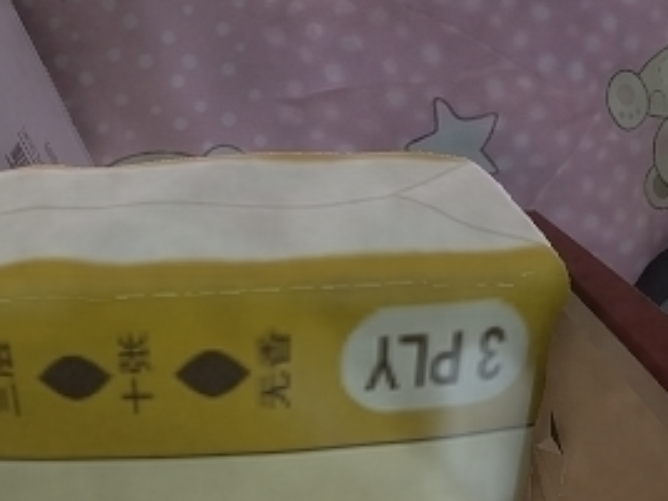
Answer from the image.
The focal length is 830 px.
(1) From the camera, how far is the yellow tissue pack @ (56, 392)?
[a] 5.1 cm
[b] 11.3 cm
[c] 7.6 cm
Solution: [a] 5.1 cm
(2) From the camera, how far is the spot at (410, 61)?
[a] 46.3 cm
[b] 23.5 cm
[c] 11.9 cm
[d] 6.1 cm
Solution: [b] 23.5 cm
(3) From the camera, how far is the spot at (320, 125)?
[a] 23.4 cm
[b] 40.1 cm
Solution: [a] 23.4 cm
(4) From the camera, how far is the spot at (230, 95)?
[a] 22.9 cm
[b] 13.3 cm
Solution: [a] 22.9 cm
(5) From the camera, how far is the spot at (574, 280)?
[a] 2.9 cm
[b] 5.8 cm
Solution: [b] 5.8 cm
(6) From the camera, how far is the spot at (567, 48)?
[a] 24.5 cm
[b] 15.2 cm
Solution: [a] 24.5 cm
